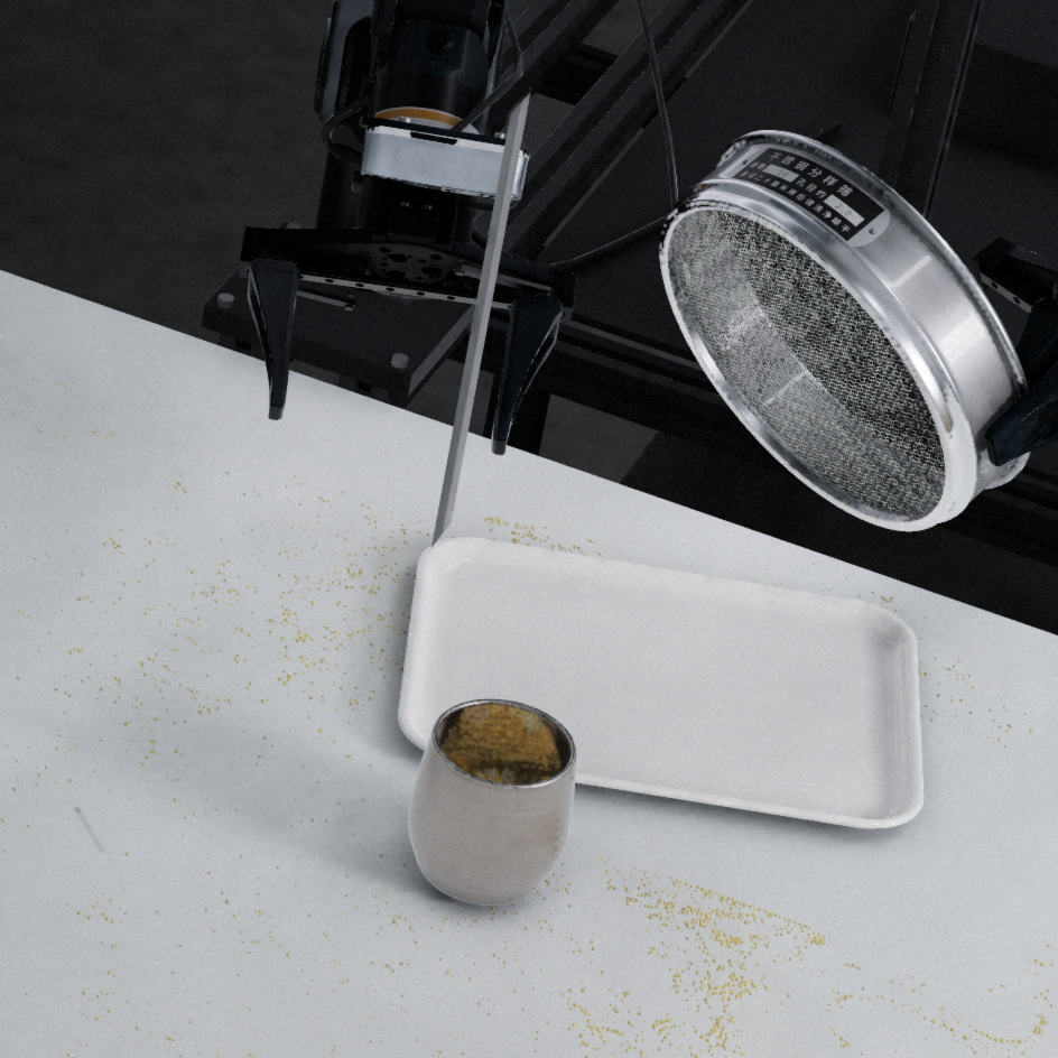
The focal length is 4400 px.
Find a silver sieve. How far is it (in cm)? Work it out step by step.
Pixel: (815, 174)
Endpoints: (709, 174), (981, 491)
Size in the image = sqrt((981 - 709)^2 + (491 - 174)^2) = 418 px
Physical size: about 19.4 cm
Distance = focal length * physical size / size in the image = 4400 * 19.4 / 418 = 204.2 cm
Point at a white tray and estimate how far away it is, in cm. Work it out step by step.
Pixel: (632, 680)
Endpoints: (407, 640), (919, 724)
Size in the image = sqrt((919 - 407)^2 + (724 - 640)^2) = 519 px
Physical size: about 26.1 cm
Distance = focal length * physical size / size in the image = 4400 * 26.1 / 519 = 221.3 cm
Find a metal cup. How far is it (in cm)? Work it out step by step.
Pixel: (523, 824)
Endpoints: (472, 903), (512, 701)
Size in the image = sqrt((512 - 472)^2 + (903 - 701)^2) = 206 px
Physical size: about 9.5 cm
Distance = focal length * physical size / size in the image = 4400 * 9.5 / 206 = 202.9 cm
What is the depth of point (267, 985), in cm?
196.4
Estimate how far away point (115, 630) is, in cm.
217.2
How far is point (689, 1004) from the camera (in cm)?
200.8
